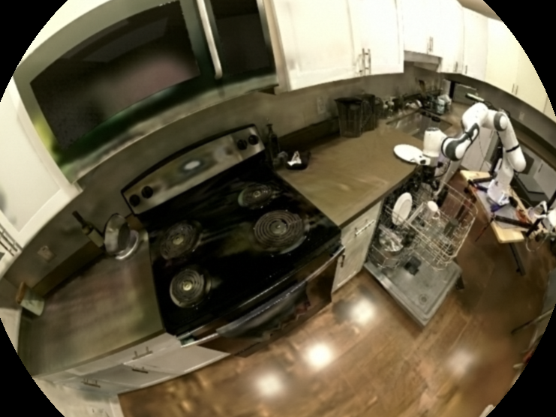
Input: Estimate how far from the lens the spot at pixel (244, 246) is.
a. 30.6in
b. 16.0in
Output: a
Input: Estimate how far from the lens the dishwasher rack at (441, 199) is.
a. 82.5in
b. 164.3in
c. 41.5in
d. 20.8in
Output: c
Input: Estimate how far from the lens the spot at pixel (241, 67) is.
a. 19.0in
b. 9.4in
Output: a
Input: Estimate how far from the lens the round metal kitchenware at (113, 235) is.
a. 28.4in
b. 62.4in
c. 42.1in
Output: a
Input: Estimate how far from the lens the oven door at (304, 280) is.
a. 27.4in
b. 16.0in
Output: a
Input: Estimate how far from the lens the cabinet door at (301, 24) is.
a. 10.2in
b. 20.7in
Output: b
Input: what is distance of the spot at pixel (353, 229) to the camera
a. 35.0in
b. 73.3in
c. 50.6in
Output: a
